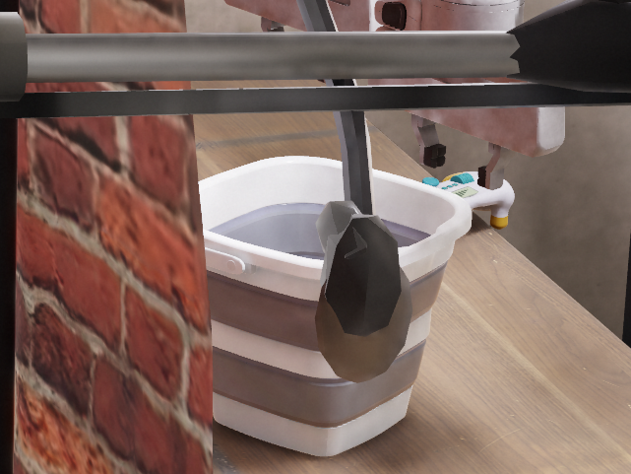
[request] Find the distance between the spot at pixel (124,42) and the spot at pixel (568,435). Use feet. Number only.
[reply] 6.7
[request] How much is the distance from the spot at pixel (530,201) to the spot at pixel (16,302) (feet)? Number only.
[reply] 5.8
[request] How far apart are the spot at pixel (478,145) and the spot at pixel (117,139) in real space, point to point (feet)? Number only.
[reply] 6.2
